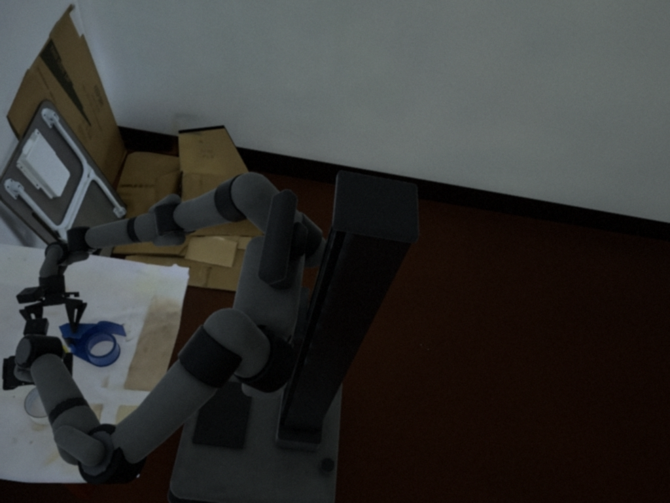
quick q: the blue tape dispenser located at (80, 346) under 2 meters from the cam? (yes/no)

yes

Of the two, the brown flattened box located at (73, 85) and the pale cardboard strip located at (212, 249), which one is farther back?

The farther one is the pale cardboard strip.

What's the spatial distance between the brown flattened box located at (73, 85) and the pale cardboard strip located at (212, 249)? Roughly is fine.

Looks like 0.8 meters.

